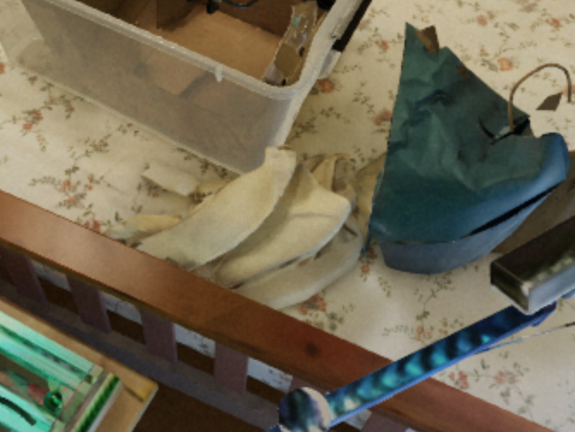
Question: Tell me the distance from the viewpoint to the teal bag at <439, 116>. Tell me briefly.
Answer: The camera is 99.3cm from the teal bag at <439, 116>.

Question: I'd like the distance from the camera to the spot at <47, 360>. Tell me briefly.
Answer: Around 98.5cm.

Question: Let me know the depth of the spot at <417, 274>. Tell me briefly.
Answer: 115.2cm or so.

